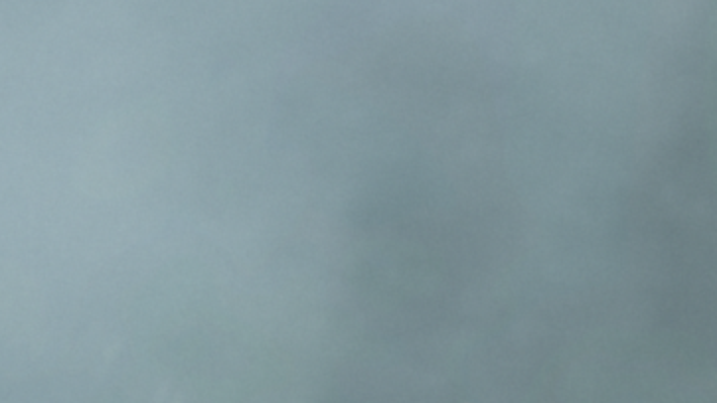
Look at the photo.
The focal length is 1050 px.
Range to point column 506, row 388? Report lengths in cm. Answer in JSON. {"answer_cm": 30.3}
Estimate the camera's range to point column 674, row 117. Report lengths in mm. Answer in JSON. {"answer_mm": 292}
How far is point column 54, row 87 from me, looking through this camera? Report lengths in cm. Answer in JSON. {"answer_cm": 27.0}
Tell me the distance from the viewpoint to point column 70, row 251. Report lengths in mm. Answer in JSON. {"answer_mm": 280}
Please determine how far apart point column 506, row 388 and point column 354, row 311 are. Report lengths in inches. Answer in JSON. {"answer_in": 1.9}
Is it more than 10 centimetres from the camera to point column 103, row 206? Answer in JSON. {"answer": true}
